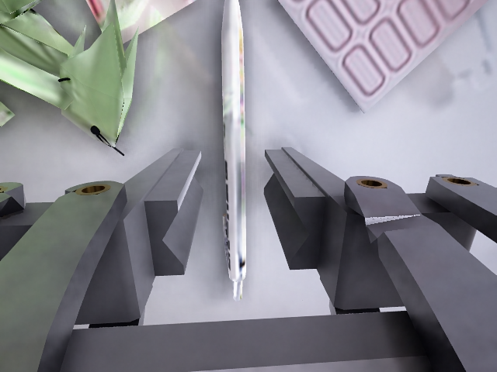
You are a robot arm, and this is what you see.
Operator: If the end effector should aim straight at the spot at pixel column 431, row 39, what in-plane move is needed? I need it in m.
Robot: 0.085 to the right, 0.055 up
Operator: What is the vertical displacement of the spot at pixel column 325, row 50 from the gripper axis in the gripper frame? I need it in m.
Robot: 0.051 up
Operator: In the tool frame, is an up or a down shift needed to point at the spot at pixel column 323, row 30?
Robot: up
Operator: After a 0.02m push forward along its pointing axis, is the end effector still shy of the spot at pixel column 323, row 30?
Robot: No.
